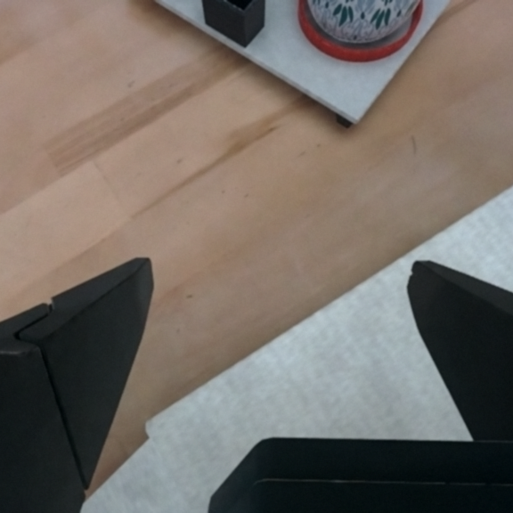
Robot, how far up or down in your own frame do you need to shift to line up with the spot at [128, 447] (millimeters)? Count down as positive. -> 117
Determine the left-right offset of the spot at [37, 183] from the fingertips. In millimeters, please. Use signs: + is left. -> 134
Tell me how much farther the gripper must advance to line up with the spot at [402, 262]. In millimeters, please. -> 41
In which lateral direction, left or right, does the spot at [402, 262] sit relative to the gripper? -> right
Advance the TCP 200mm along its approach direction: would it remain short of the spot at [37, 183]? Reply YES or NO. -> NO
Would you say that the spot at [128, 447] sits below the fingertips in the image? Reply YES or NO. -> YES
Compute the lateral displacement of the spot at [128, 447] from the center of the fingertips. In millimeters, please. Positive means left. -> 67
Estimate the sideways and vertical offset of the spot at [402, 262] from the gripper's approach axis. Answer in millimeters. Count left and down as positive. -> (-53, 16)
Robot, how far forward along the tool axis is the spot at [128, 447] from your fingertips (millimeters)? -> 30
